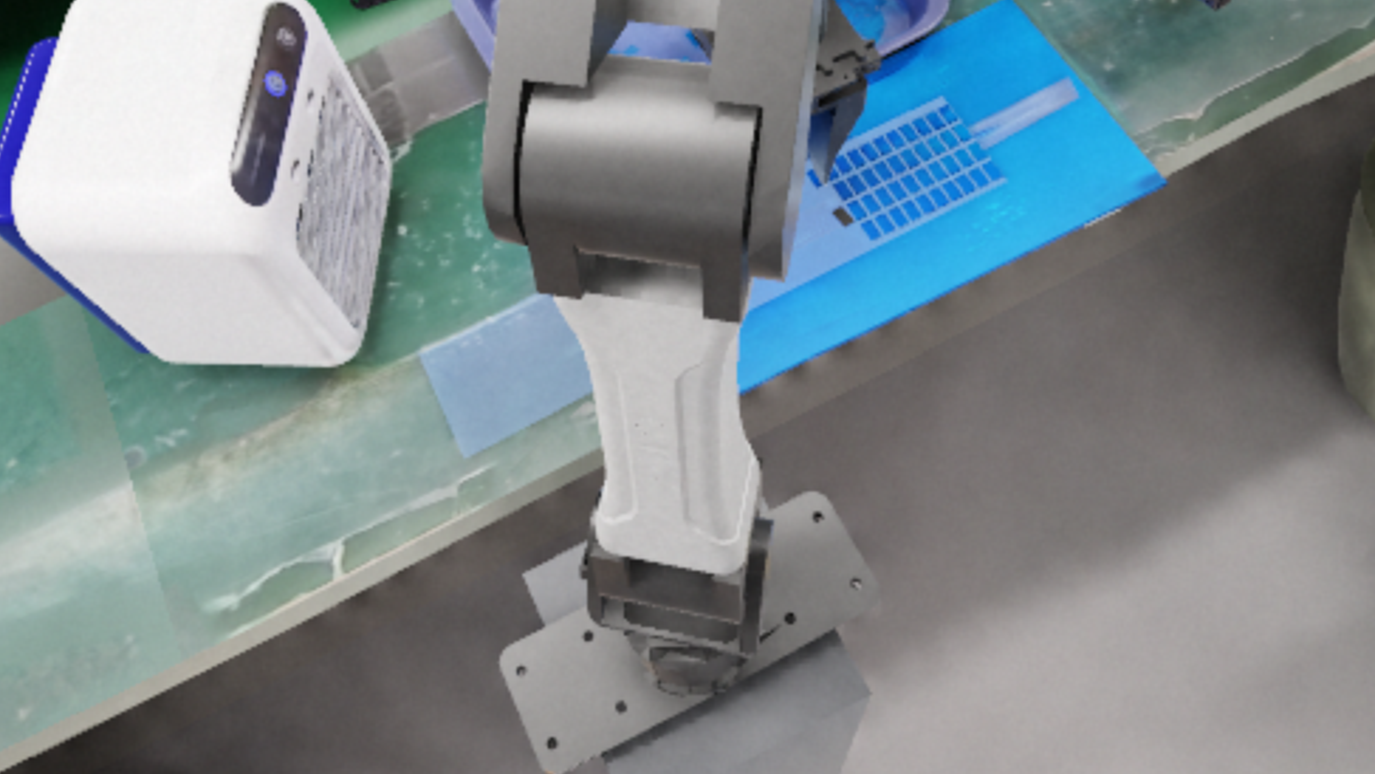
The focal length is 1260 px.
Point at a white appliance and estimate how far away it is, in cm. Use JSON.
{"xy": [207, 125], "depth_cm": 61.9}
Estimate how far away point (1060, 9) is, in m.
0.834
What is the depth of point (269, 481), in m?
0.756
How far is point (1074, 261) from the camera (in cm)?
152.7
